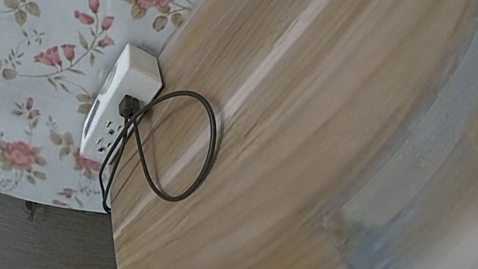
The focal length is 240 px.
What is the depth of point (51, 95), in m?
0.28
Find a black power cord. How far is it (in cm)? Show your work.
Pixel: (144, 108)
Opposite edges: (156, 194), (159, 97)
Apparent size = sqrt((159 - 156)^2 + (194 - 97)^2) = 97 px
Physical size ≈ 7.6 cm
Distance = focal length * physical size / apparent size = 240 * 7.6 / 97 = 18.8 cm
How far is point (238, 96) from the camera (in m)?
0.15
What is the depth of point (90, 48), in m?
0.26
